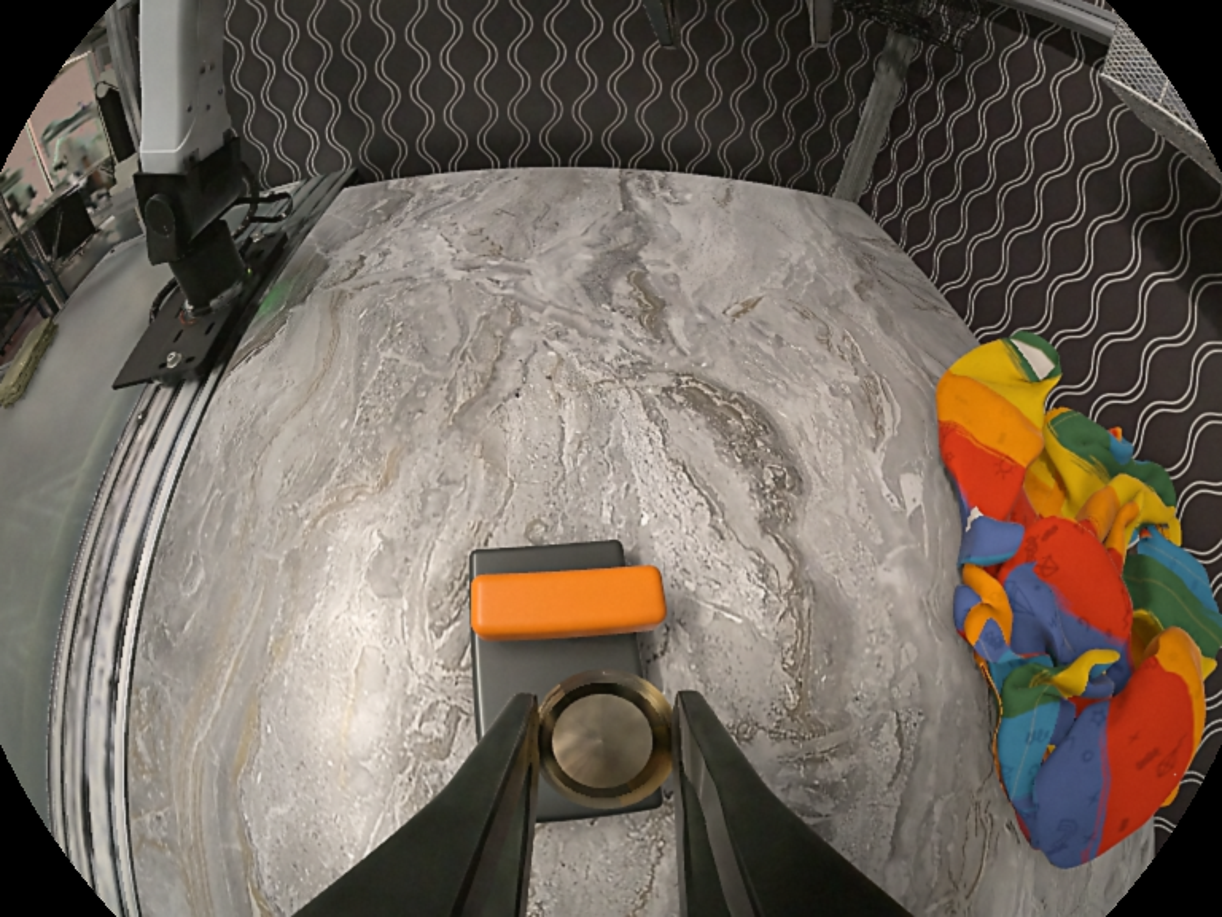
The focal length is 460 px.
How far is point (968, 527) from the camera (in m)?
0.22
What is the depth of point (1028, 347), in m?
0.26
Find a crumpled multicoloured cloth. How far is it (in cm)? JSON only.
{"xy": [1081, 553], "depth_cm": 16.4}
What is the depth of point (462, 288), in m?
0.33
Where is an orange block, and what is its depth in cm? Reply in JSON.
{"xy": [591, 604], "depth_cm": 16.4}
